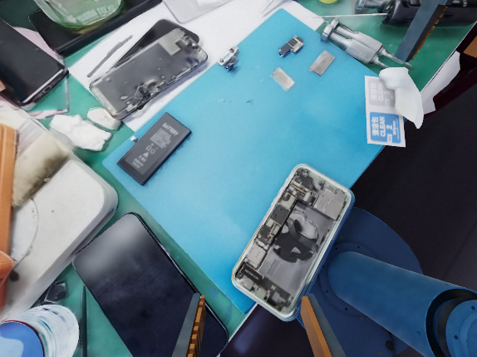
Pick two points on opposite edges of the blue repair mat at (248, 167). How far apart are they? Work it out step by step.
Actual size: about 32.1 cm
Endpoints: (172, 239), (360, 63)
Size in the image = sqrt((360 - 172)^2 + (239 - 63)^2) = 258 px
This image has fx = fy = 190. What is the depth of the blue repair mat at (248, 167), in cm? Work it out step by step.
Distance = focal length * actual size / size in the image = 190 * 32.1 / 258 = 23.6 cm
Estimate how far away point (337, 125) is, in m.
0.23
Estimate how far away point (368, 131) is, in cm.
22.5
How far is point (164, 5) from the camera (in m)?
0.27
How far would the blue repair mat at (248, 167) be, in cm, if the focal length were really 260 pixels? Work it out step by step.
Distance = focal length * actual size / size in the image = 260 * 32.1 / 258 = 32.3 cm
